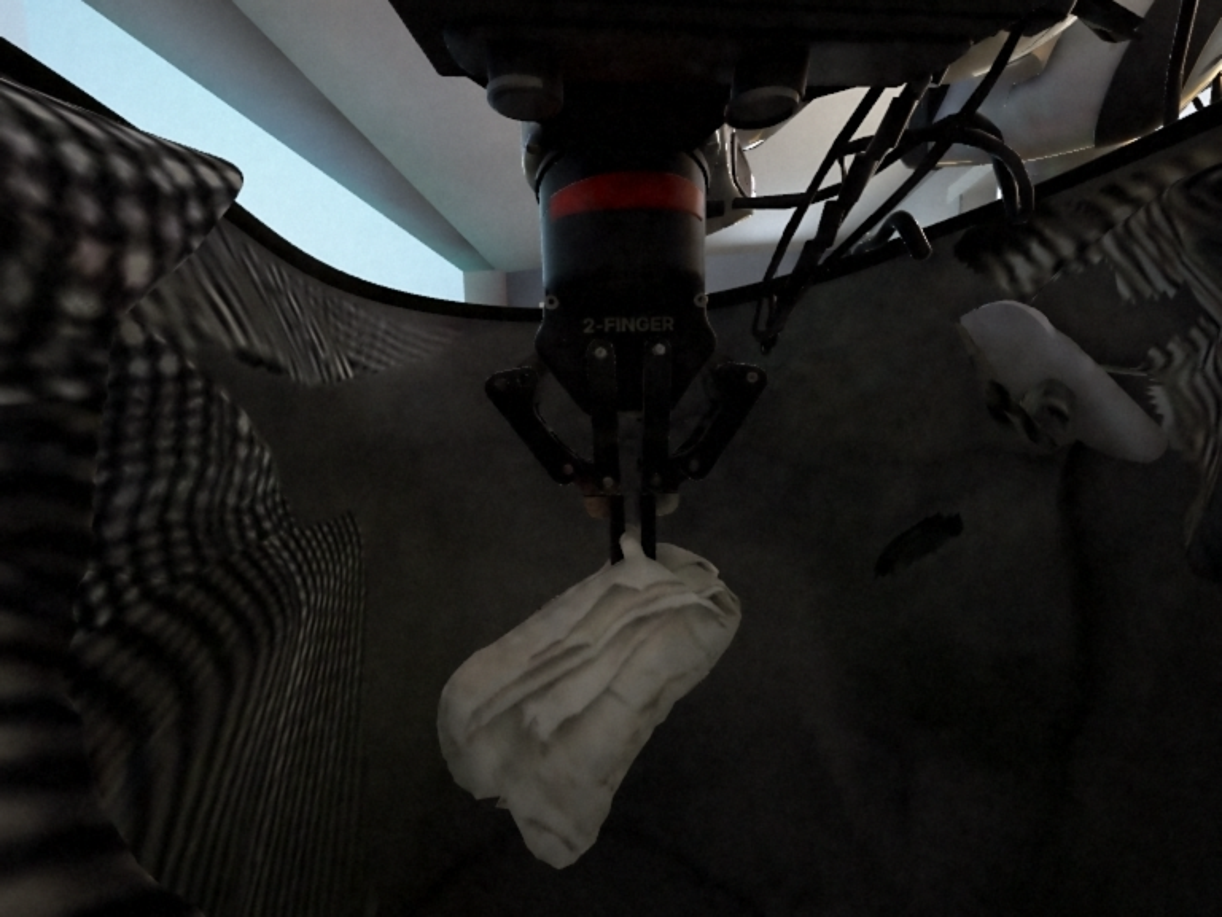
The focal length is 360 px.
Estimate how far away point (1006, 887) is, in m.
0.13
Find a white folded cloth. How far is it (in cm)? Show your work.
Pixel: (581, 682)
Edge pixels: (508, 632), (653, 730)
Size in pixels = √((653 - 508)² + (730 - 632)²) = 175 px
Real size ≈ 6.8 cm
Distance = focal length × real size / size in pixels = 360 × 6.8 / 175 = 14.0 cm
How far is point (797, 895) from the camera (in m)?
0.23
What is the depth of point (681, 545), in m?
0.28
